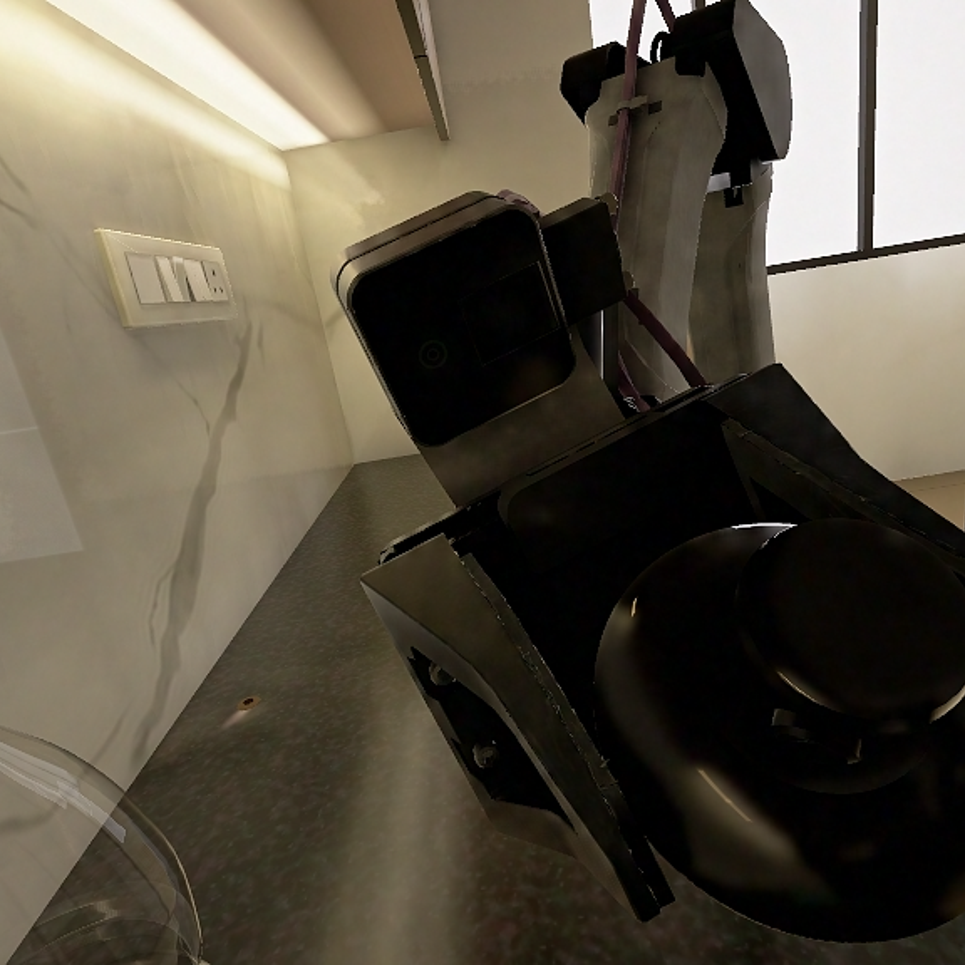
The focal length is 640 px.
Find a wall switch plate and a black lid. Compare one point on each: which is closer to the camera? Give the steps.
Wall switch plate: pixel (156, 294), depth ≈ 63.3 cm
Black lid: pixel (903, 783), depth ≈ 7.6 cm
Depths: 7.6 < 63.3
Closer to the camera: black lid
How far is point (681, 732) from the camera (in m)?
0.084
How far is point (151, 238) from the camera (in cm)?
64.3
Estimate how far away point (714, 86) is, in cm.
31.9
